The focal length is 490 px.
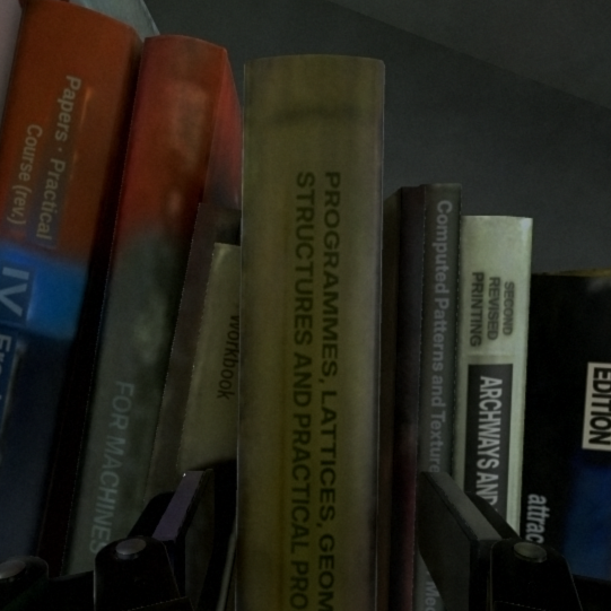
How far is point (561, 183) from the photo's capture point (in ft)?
1.08

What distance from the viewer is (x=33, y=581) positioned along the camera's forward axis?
0.242 feet

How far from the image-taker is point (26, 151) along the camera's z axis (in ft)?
0.50

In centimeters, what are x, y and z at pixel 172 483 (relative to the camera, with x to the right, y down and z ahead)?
(-4.3, 5.7, 15.4)

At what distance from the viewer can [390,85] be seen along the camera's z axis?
330 mm

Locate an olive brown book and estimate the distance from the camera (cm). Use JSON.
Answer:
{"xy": [287, 350], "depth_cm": 10.0}

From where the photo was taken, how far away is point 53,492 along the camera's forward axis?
0.17 metres

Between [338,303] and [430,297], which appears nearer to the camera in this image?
[338,303]

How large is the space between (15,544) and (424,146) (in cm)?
30.7

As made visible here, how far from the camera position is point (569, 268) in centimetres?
33.0

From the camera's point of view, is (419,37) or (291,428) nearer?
(291,428)

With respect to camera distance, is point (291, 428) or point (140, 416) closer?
point (291, 428)

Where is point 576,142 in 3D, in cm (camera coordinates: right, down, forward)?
(17.5, -10.5, 33.0)

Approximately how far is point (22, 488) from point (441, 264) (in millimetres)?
154

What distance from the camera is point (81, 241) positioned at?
0.16m

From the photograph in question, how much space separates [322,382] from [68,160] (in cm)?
11.5

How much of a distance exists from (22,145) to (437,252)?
13.4 cm

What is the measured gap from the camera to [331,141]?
0.10m

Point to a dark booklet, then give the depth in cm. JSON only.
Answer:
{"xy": [434, 409], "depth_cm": 15.2}
